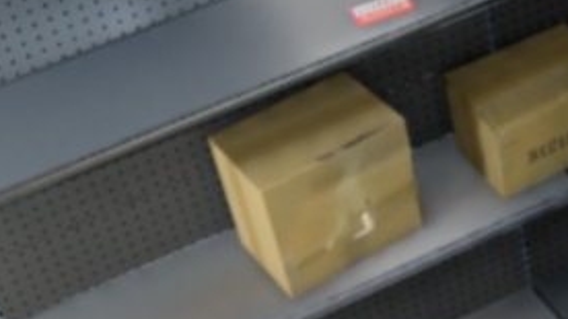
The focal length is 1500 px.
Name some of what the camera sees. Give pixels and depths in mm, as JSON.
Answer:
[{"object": "sticker", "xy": [402, 5], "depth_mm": 2261}, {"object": "cardboard box", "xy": [540, 87], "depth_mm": 2495}]

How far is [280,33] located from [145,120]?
10.15 inches

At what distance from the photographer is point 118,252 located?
260.4 cm

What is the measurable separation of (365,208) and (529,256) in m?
0.66

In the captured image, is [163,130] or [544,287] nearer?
[163,130]

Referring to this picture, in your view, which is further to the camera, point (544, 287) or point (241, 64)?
point (544, 287)

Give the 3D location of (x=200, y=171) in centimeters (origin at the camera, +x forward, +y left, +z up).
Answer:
(258.2, 14.1, -2.1)

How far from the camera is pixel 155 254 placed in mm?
2636

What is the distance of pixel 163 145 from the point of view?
252.2 centimetres

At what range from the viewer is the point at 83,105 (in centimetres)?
224.4

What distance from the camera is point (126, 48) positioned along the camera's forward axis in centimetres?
234.9

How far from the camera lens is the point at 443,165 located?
266.0 centimetres

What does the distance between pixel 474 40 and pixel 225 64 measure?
0.59 metres

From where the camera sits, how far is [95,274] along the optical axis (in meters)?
2.61

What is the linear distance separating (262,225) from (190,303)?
0.21 m

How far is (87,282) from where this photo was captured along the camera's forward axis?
2614mm

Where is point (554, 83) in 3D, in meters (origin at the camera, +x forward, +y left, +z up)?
(2.491, -0.453, 0.127)
